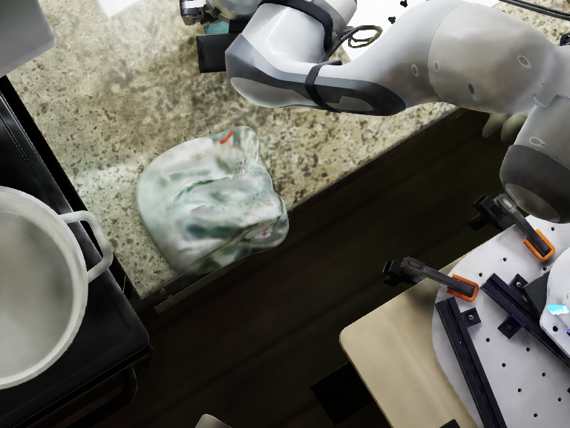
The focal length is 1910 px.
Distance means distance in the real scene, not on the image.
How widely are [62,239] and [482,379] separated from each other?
2.031ft

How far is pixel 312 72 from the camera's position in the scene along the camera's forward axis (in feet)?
6.954

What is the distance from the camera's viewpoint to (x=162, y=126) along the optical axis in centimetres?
250.1

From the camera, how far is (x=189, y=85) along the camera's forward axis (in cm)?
251.1

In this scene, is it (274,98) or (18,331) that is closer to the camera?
(274,98)

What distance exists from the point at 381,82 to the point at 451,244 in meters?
1.368

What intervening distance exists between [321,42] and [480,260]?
1.818 feet

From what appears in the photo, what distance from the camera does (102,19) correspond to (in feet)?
8.237

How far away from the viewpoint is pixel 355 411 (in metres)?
3.253

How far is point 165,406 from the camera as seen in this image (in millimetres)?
3314

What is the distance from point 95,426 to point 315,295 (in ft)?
1.467

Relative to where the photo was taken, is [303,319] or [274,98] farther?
[303,319]

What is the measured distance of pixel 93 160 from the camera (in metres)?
2.486

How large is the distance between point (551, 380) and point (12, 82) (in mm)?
832

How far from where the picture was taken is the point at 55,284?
239.5 cm

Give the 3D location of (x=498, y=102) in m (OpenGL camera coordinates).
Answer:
(0.220, 0.115, -1.968)

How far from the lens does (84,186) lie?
248.1 centimetres

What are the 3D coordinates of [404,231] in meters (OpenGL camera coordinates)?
(0.211, -0.031, -3.392)

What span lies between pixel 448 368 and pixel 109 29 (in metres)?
0.647

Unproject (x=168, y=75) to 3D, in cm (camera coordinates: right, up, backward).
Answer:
(-15.3, 18.2, -251.0)

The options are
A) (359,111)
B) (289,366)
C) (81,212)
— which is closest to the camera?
(359,111)

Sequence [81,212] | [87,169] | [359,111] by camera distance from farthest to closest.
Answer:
[87,169], [81,212], [359,111]
